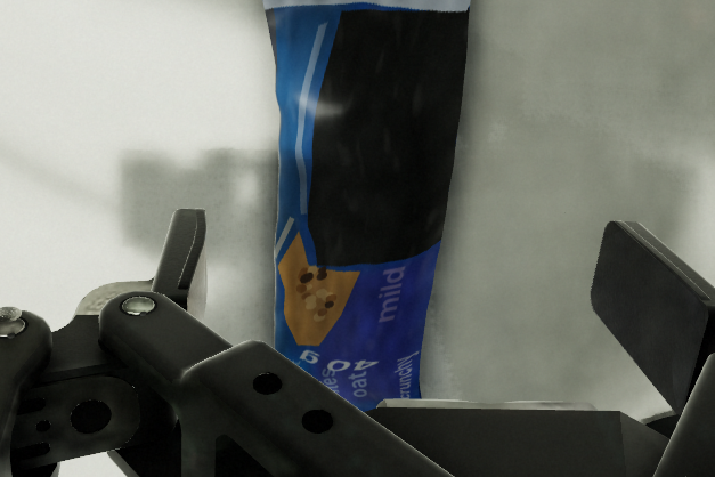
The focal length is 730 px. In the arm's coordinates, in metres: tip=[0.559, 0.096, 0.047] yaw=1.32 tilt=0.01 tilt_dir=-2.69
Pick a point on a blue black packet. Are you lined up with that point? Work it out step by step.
Blue black packet: at (331, 309)
Going straight down, the gripper lands at: (379, 188)
Error right in the image ~ -0.010 m
Error up in the image ~ -0.036 m
Image right, in the arm's axes = (cos(yaw), sin(yaw)) = (cos(1.32), sin(1.32)) = (0.248, 0.969)
Image up, in the arm's axes = (-sin(yaw), cos(yaw)) = (-0.969, 0.248)
Move = error right * image right + error up * image up = -0.010 * (0.248, 0.969) + (-0.036) * (-0.969, 0.248) = (0.032, -0.019) m
Goal = tip + move = (0.559, 0.096) + (0.032, -0.019) = (0.591, 0.077) m
Length of the move = sqrt(0.032**2 + (-0.019)**2) = 0.037 m
Lined up (within 0.02 m)? 0.037 >= 0.02, so no
